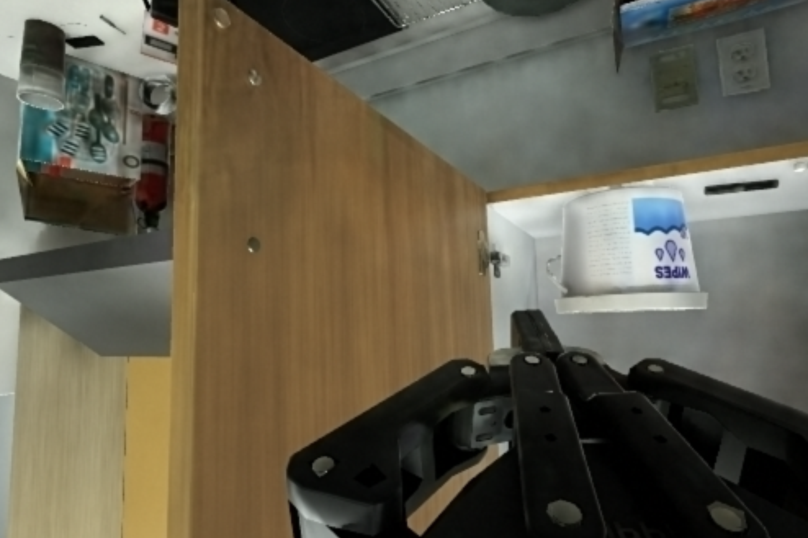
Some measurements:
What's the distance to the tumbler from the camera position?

965 millimetres.

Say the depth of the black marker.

568 millimetres.

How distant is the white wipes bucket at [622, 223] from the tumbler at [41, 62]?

1216 millimetres.

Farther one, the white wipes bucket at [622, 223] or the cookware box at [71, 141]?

The cookware box.

